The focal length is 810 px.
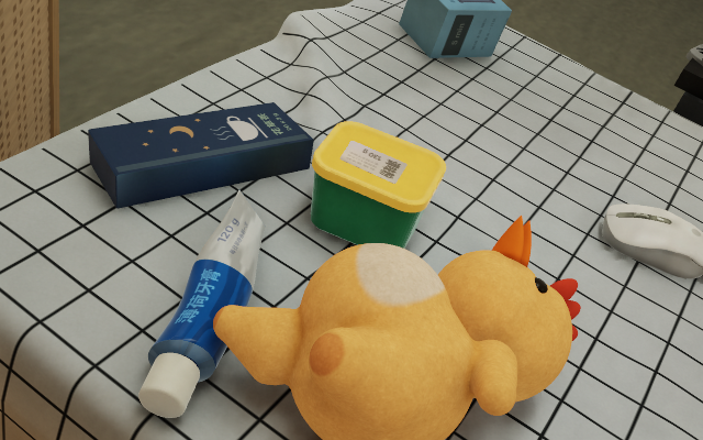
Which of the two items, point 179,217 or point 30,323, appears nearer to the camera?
point 30,323

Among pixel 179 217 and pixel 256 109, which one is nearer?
pixel 179 217

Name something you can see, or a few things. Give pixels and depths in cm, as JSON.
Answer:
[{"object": "yellow-lidded green box", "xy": [369, 220], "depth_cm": 58.7}, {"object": "white mouse", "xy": [671, 248], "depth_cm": 66.4}, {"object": "yellow plush toy", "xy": [405, 369], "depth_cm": 40.3}, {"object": "dark blue box", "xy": [204, 144], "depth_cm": 61.0}]

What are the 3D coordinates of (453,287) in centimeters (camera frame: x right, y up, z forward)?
(6.1, -4.0, 48.3)

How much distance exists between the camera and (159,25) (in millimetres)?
2246

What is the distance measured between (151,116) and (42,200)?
0.458 ft

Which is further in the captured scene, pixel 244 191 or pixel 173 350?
pixel 244 191

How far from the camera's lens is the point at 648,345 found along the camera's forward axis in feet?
1.99

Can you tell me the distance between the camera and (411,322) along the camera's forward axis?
421mm

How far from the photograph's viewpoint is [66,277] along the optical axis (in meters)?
0.52

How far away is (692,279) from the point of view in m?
0.68

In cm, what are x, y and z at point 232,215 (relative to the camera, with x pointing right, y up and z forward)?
(-8.3, 0.3, 56.6)

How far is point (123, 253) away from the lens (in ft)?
1.80

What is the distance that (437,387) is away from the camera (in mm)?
414

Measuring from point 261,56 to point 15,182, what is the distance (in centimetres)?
29.8

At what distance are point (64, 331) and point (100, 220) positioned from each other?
10.3 cm

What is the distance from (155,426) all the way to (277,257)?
0.16 m

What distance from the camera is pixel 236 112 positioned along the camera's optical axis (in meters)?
0.65
